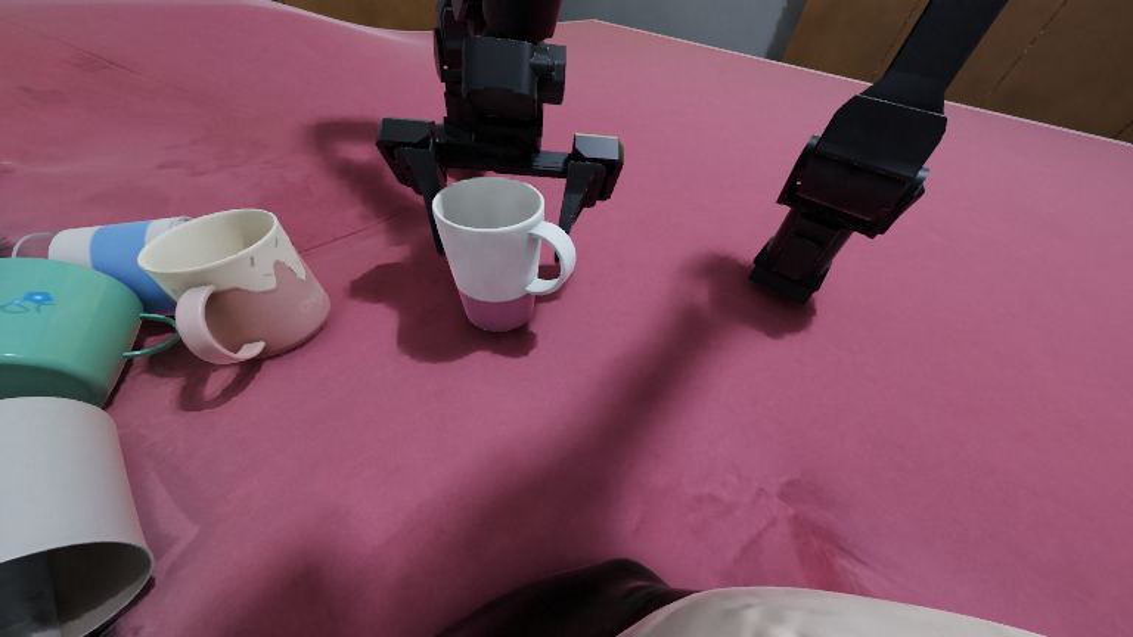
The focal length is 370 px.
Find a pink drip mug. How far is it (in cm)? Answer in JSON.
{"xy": [244, 277], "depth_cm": 25.1}
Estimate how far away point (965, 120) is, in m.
0.987
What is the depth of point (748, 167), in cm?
62.5
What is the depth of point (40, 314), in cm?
23.3
